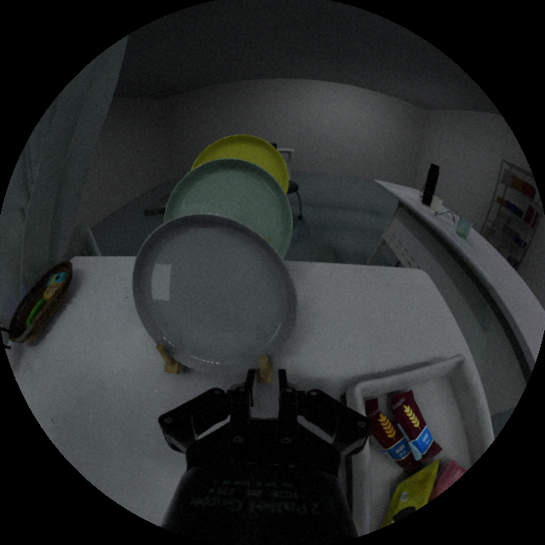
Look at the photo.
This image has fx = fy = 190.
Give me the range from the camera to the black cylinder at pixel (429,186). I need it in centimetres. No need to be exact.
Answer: 71 cm
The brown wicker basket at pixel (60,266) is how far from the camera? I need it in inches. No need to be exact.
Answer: 14 in
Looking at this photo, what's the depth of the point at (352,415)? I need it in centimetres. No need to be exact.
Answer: 9 cm
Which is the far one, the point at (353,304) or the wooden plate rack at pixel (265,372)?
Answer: the point at (353,304)
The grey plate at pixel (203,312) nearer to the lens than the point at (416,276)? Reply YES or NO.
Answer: YES
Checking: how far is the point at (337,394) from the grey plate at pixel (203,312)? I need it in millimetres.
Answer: 192 mm
